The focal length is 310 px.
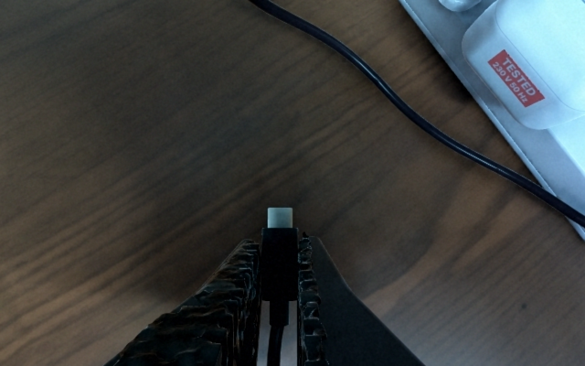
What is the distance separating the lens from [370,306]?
0.14 metres

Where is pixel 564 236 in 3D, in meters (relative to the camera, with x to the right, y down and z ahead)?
(0.129, 0.025, 0.147)

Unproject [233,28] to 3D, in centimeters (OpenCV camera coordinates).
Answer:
(-2.9, -7.6, 15.2)

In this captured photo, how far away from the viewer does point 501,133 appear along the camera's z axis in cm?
15.0

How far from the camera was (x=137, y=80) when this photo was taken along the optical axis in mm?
146

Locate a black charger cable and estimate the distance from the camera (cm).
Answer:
(579, 219), 12.9 cm

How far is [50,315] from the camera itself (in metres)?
0.13

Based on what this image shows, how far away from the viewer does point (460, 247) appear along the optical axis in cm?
14.3

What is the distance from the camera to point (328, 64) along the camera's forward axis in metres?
0.15

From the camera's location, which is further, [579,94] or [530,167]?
[530,167]

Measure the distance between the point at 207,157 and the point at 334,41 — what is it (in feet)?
0.25

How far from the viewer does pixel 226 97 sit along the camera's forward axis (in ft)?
0.48

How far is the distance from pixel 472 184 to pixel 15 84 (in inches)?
8.57

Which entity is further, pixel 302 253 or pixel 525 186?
pixel 525 186

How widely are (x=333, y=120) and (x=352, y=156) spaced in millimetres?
19

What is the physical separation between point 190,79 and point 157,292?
9.8 cm

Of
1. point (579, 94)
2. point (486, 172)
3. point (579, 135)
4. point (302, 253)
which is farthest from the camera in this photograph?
point (486, 172)

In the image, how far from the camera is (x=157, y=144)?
5.59 inches
